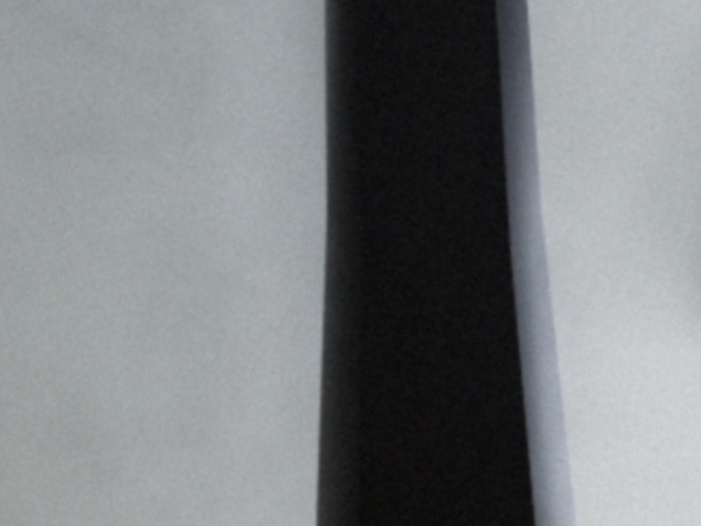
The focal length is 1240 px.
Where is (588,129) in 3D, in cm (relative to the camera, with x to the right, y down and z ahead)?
(2.2, -1.2, 11.1)

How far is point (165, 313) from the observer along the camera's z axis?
0.094 meters

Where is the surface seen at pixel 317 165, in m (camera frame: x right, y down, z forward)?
(-0.003, -0.008, 0.097)

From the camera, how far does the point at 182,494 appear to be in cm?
10.2

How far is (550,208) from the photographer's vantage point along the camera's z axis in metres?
0.112

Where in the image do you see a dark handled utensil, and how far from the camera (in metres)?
[437, 413], 0.065 metres

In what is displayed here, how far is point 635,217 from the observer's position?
0.390 ft

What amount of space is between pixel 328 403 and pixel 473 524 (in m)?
0.010

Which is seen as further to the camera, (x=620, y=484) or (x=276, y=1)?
(x=620, y=484)

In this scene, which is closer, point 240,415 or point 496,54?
point 496,54

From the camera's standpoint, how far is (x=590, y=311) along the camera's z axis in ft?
0.395

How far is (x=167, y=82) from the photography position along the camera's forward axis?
87 millimetres

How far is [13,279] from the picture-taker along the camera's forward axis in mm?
87

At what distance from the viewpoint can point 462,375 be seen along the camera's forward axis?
0.212ft

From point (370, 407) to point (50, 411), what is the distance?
35mm

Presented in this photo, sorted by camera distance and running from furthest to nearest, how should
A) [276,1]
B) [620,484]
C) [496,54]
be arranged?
[620,484]
[276,1]
[496,54]

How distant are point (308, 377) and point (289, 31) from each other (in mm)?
30

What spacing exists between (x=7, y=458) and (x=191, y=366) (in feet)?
0.050
